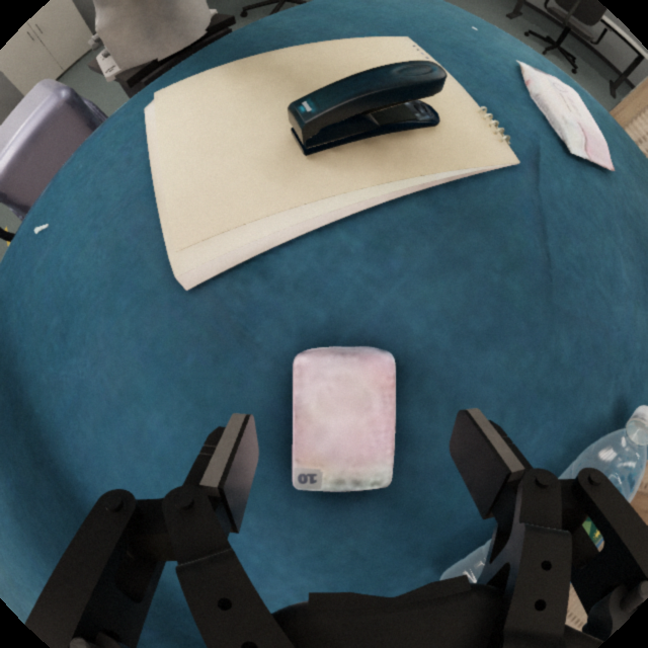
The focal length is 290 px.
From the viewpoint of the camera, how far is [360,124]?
17.0 centimetres

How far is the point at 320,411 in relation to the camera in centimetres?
14.3

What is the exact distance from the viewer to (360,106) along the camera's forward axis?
0.500 ft

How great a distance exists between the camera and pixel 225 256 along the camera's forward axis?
176 millimetres

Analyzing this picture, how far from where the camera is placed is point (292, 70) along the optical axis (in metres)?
0.20

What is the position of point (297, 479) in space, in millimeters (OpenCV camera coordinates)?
(-14, 81, 138)

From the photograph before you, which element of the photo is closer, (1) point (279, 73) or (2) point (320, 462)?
(2) point (320, 462)

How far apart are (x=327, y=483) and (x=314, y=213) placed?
16.1 centimetres

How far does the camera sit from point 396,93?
0.15m

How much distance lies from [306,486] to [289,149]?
0.720 ft

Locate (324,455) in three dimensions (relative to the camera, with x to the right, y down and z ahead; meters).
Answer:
(0.000, 0.067, 0.139)

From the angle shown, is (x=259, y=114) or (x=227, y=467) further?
(x=259, y=114)

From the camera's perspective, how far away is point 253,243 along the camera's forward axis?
17.7 cm

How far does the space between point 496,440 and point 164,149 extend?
286mm

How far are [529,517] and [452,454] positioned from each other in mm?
54

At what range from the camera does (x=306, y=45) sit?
211 millimetres
